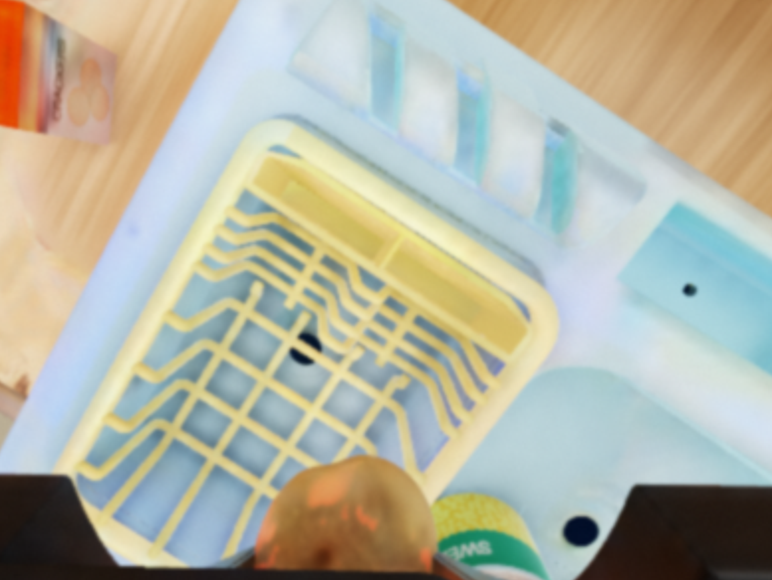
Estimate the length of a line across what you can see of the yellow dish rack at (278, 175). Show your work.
True span ≈ 12.8 cm
Edges: (148, 301), (442, 492)
Span in the image = √((442 − 148)² + (492 − 301)²) = 351 px
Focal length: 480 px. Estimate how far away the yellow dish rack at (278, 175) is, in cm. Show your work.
Depth = focal length × true span / span in the image = 480 × 12.8 / 351 = 17.5 cm
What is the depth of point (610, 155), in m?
0.14
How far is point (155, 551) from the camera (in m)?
0.19
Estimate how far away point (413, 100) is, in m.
0.14
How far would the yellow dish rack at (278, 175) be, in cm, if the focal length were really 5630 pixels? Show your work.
Depth = focal length × true span / span in the image = 5630 × 12.8 / 351 = 205.3 cm
